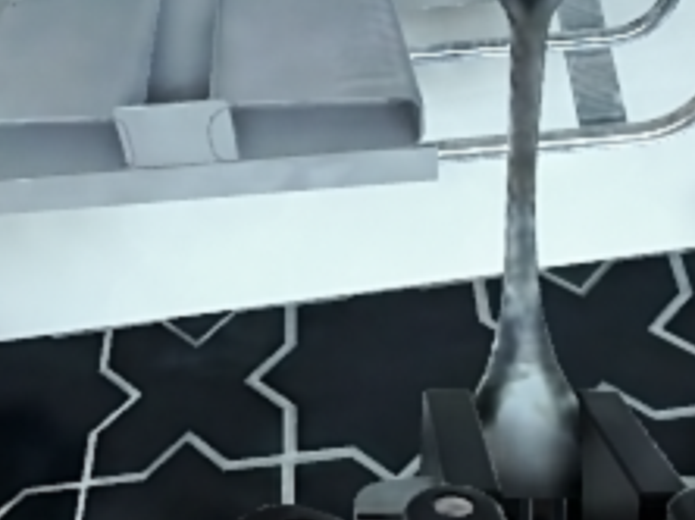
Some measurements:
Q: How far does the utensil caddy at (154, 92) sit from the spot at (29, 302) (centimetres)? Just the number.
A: 26.1
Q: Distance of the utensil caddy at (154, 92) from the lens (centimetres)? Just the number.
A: 36.0
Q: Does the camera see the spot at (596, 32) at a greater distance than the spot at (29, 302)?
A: Nope
